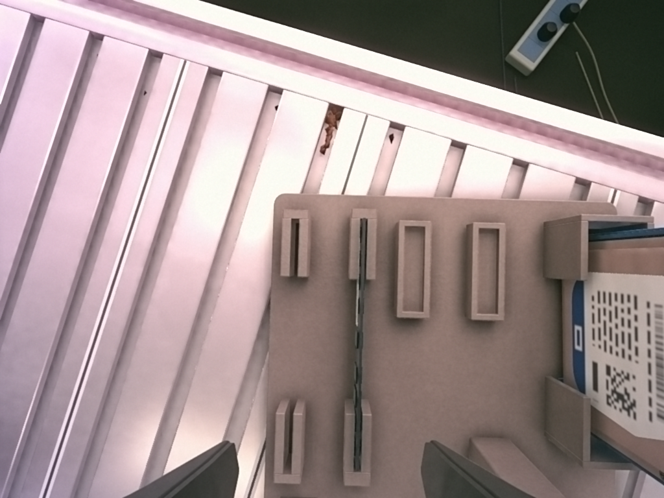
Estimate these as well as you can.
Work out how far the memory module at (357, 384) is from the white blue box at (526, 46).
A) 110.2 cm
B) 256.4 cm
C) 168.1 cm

A) 110.2 cm

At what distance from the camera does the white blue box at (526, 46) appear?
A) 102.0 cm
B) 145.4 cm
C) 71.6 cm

A) 102.0 cm

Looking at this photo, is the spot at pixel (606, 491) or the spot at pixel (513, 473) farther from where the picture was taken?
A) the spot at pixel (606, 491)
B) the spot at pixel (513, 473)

A) the spot at pixel (606, 491)

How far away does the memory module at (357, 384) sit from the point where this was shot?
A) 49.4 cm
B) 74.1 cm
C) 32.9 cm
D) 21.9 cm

D) 21.9 cm

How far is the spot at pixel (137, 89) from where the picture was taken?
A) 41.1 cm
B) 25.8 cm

B) 25.8 cm

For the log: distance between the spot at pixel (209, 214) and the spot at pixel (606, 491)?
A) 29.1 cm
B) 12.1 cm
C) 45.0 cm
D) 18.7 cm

A) 29.1 cm

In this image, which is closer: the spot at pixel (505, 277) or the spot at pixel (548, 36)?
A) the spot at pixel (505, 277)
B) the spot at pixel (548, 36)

A) the spot at pixel (505, 277)

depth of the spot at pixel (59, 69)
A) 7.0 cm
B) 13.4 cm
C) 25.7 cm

C) 25.7 cm

